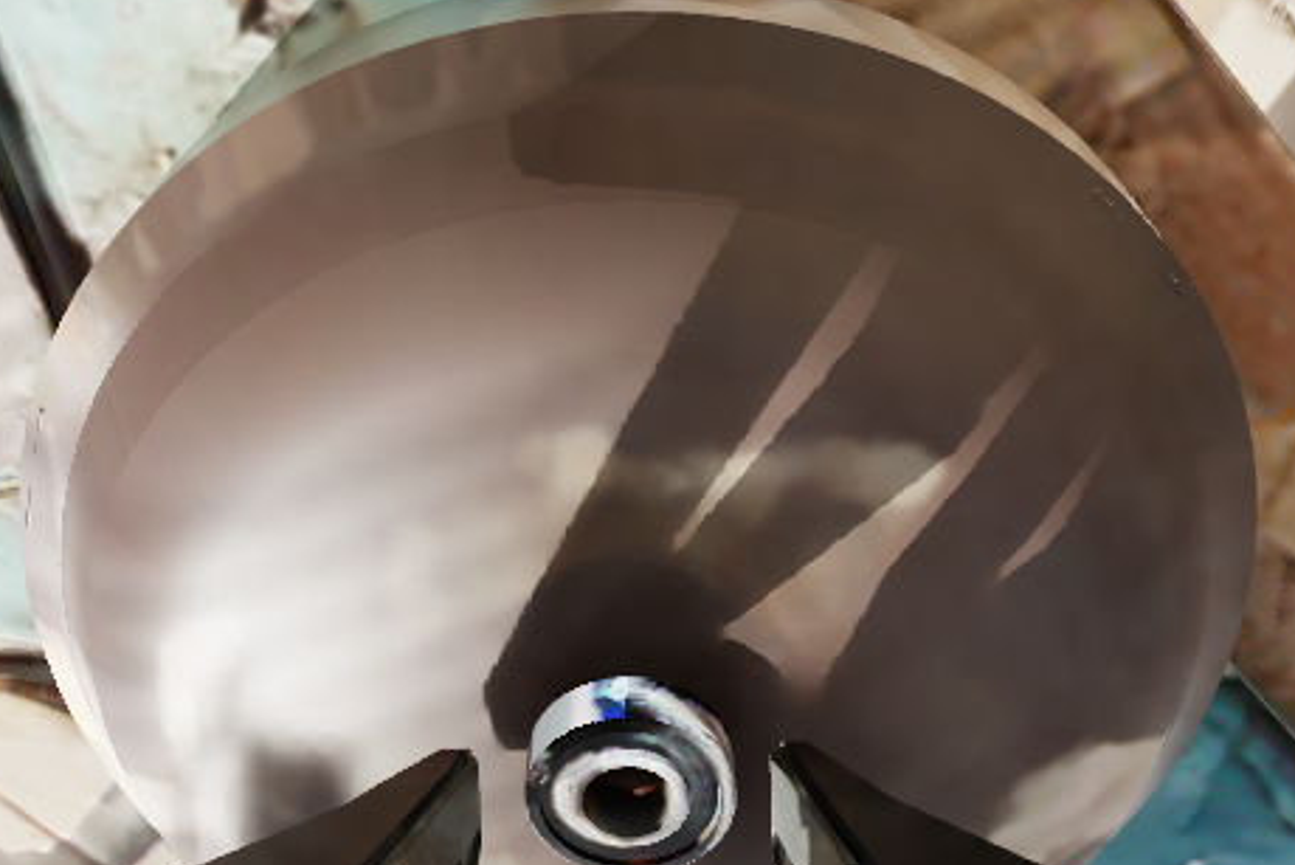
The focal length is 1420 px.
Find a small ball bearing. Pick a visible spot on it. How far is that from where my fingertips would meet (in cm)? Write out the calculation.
Where the fingertips would meet: at (631, 802), depth ≈ 18.6 cm
Small ball bearing: at (654, 843), depth ≈ 19.1 cm
Forward = object depth - fingertip depth = 19.1 - 18.6 = 0.5 cm
Right of the fingertips ≈ 0.3 cm
Down from the fingertips ≈ 0.7 cm
Straight-line distance = √(forward² + right² + down²) = √(0.5² + 0.3² + 0.7²) = 0.9 cm
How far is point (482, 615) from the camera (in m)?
0.18
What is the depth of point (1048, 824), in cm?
20.5
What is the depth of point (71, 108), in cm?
20.5
